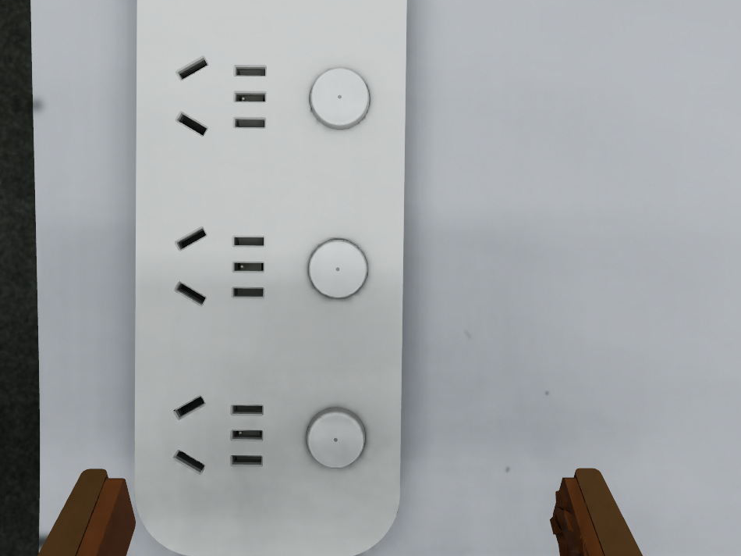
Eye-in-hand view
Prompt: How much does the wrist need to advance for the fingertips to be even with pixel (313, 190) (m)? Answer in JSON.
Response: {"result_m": 0.073}

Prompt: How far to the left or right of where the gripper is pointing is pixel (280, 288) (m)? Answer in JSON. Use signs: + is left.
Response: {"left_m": 0.016}

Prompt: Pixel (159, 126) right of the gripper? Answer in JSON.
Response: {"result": false}

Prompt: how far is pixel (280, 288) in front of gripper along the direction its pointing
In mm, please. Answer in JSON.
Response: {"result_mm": 61}

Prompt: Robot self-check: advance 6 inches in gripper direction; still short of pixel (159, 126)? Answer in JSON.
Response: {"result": false}

